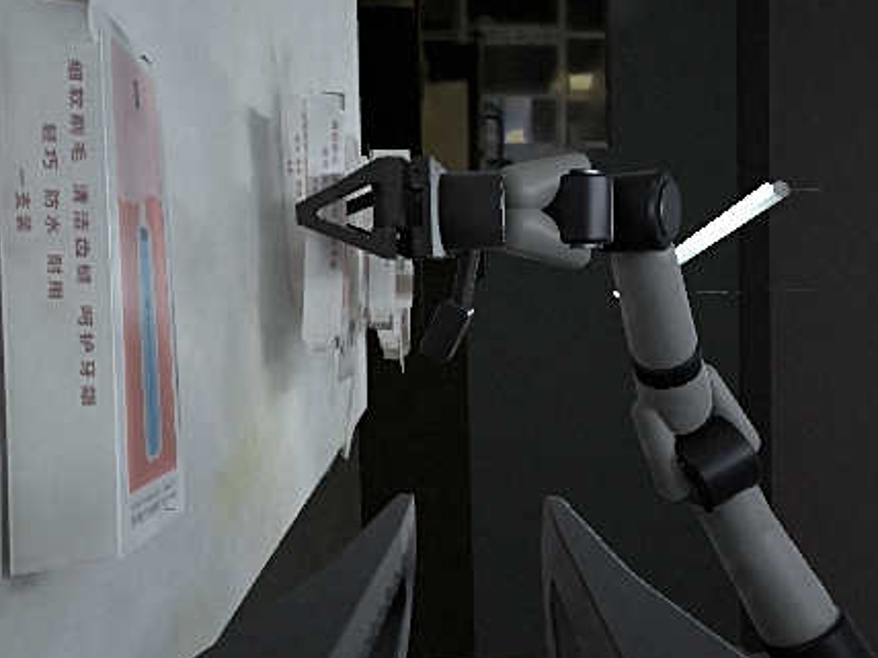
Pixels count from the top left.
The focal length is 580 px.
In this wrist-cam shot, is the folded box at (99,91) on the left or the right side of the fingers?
left
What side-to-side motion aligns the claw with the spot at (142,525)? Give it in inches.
left 4.5
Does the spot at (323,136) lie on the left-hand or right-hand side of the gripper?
left
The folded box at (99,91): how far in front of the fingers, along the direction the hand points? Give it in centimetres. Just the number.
10.2
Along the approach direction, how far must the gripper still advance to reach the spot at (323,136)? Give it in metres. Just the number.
0.344
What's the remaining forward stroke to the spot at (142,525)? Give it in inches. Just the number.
2.5
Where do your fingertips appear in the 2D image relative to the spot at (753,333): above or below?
below
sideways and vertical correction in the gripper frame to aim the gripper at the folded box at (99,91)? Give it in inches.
left 4.6, up 3.0
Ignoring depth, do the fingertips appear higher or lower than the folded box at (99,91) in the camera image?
lower
